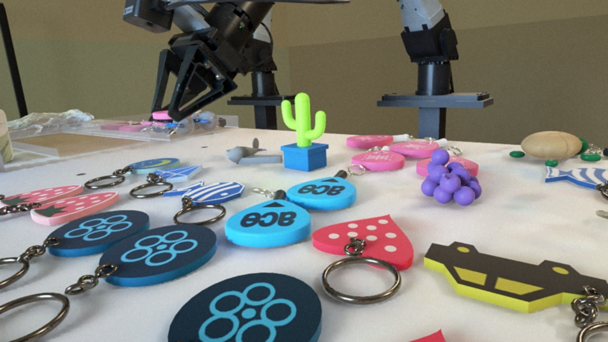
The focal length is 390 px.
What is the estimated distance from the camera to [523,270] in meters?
0.143

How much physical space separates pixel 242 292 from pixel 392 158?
206mm

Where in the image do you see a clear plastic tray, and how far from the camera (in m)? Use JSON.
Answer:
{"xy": [60, 142], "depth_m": 0.544}

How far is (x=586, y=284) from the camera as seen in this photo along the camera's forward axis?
0.434 feet

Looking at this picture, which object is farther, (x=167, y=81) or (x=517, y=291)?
(x=167, y=81)

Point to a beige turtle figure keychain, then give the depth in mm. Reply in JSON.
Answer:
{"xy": [551, 148], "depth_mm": 302}

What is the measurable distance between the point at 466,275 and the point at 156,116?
1.283ft

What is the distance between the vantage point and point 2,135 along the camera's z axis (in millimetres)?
416

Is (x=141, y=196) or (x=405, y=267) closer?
(x=405, y=267)

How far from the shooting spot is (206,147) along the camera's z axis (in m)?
0.455

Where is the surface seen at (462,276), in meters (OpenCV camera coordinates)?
(0.057, 0.038, 0.141)

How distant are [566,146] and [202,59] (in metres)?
0.361

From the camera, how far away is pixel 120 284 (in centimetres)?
15.4

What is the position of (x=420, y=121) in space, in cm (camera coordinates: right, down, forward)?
(23.6, -10.1, 80.0)

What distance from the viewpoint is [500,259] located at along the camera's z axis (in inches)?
5.99

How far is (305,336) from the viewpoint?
113 mm

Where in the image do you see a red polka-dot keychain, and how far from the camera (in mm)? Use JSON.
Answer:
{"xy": [367, 241], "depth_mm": 173}

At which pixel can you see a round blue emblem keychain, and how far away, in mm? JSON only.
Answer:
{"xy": [165, 253], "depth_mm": 172}

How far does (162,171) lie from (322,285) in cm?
22.5

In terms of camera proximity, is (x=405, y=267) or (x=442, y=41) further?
(x=442, y=41)

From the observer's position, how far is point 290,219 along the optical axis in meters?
0.195
